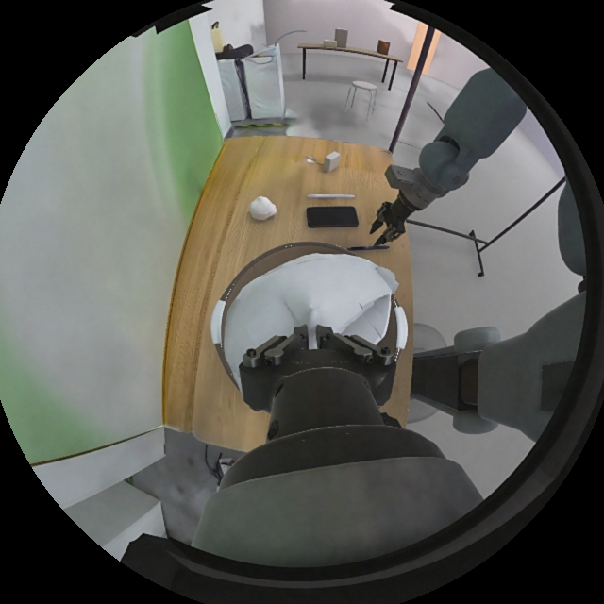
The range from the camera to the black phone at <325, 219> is 25.3 in.
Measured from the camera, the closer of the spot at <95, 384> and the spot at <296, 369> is the spot at <296, 369>.
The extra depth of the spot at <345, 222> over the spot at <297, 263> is 12.7 in.
